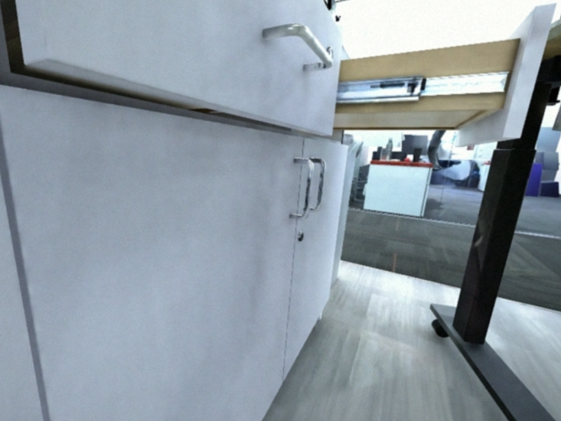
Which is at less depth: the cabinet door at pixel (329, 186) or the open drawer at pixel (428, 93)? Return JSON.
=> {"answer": "open drawer"}
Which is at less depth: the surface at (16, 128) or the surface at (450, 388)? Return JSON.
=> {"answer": "surface at (16, 128)"}
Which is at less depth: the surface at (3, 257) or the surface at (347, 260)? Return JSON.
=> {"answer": "surface at (3, 257)"}
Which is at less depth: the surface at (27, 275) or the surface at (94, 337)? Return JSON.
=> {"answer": "surface at (27, 275)"}
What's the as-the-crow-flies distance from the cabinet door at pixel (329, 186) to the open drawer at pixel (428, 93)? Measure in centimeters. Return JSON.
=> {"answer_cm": 34.0}
